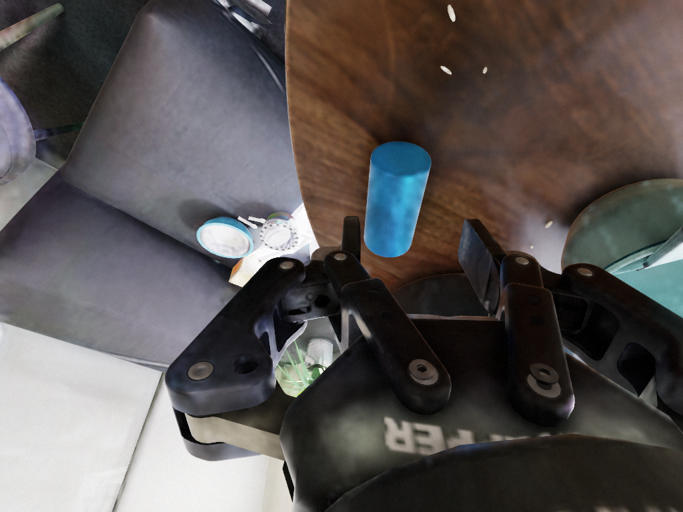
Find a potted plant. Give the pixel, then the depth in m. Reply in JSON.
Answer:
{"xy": [322, 349], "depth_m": 1.419}

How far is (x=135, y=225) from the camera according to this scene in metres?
1.24

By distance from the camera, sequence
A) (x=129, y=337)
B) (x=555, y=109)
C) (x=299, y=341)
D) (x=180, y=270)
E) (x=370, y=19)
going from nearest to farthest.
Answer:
(x=370, y=19)
(x=555, y=109)
(x=129, y=337)
(x=180, y=270)
(x=299, y=341)

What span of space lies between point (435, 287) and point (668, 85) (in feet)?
0.50

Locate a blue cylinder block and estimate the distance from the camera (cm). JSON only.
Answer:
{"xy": [399, 179], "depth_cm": 16.1}

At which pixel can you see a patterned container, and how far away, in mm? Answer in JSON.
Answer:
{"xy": [282, 223], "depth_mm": 1149}

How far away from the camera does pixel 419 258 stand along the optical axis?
0.25 meters

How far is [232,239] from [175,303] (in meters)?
0.30

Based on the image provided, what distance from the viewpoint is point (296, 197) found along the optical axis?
3.769 feet

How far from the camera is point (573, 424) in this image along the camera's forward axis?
0.07 m

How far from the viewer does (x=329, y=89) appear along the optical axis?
15.9cm

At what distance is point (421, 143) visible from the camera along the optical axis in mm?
179

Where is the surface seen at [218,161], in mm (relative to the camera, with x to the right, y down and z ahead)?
(-369, -285, 1047)

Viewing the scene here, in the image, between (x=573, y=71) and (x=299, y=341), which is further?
(x=299, y=341)

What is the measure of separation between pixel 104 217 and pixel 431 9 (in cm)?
133.2

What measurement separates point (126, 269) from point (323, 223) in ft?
3.82

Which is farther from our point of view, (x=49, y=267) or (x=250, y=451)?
(x=49, y=267)

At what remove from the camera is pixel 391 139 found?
177mm

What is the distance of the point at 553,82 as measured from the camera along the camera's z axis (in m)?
0.15

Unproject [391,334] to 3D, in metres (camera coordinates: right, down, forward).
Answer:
(0.012, 0.019, 0.083)
